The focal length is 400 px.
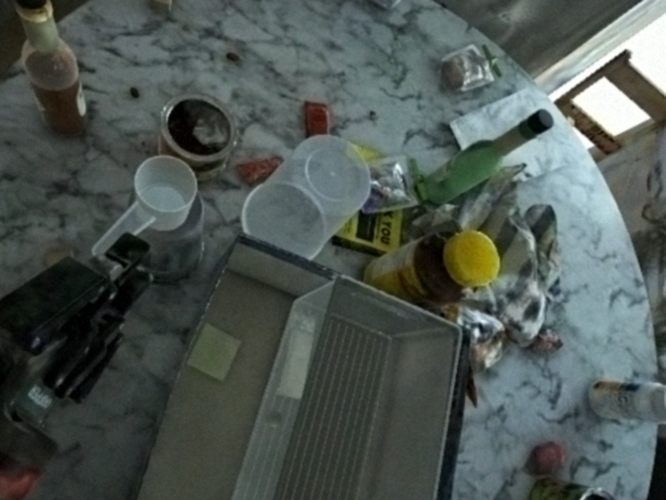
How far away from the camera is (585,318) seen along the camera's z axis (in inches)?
28.02

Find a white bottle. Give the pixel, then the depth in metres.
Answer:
(640, 406), 0.604 metres

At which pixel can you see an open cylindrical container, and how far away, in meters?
(193, 120), 0.474 meters

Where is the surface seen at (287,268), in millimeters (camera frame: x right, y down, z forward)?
(-52, 20, 415)

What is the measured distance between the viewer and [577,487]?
54.5 cm

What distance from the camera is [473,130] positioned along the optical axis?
0.697 m

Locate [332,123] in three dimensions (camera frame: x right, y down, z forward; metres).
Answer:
(-0.007, -0.181, 0.594)

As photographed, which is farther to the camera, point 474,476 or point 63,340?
point 474,476

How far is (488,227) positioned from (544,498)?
362 mm

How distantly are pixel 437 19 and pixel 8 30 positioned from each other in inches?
49.14

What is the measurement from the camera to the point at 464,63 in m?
0.717

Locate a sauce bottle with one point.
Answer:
[61,114]

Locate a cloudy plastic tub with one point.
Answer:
(275, 214)

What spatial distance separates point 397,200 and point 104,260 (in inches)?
16.78

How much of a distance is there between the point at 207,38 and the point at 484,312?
0.522 metres

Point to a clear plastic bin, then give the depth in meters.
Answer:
[340, 351], 0.493 meters

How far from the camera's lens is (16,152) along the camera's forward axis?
0.389 meters

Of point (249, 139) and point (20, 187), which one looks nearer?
point (20, 187)

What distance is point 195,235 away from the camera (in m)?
0.344

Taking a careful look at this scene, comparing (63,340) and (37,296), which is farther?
(63,340)

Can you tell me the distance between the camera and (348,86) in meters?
0.627

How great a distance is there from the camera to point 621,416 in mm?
631
